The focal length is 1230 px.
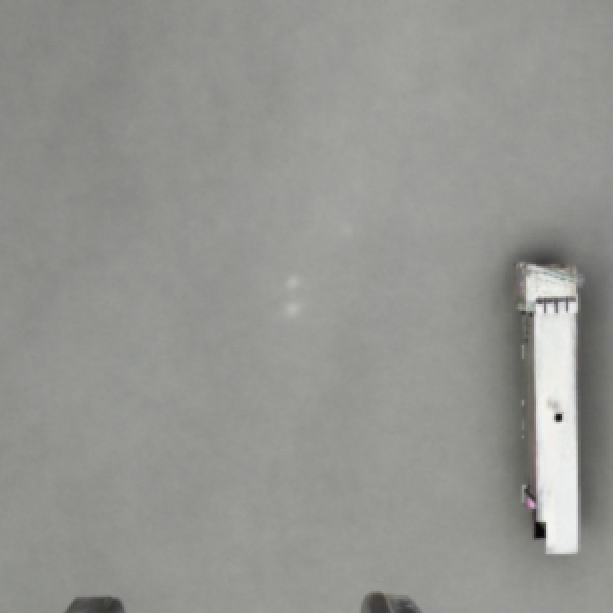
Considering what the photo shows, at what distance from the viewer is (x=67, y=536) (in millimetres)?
249

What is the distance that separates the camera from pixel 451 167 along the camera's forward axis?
247mm

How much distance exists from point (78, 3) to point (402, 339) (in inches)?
3.62

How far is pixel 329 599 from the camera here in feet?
0.82

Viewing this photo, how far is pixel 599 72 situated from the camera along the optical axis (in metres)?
0.25

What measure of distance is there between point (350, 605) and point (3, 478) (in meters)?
0.08

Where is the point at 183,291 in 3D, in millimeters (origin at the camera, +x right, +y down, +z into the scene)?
(-25, -3, 247)

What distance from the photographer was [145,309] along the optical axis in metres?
0.25

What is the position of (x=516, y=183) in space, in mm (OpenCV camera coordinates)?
(42, -24, 247)

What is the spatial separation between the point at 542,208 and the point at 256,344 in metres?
0.06

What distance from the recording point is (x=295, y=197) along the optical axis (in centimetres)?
24.7

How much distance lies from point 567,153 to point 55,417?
0.12m

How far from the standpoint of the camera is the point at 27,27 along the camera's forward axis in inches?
9.66

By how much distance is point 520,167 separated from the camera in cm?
24.7

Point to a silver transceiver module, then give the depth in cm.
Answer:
(553, 492), 23.6 cm
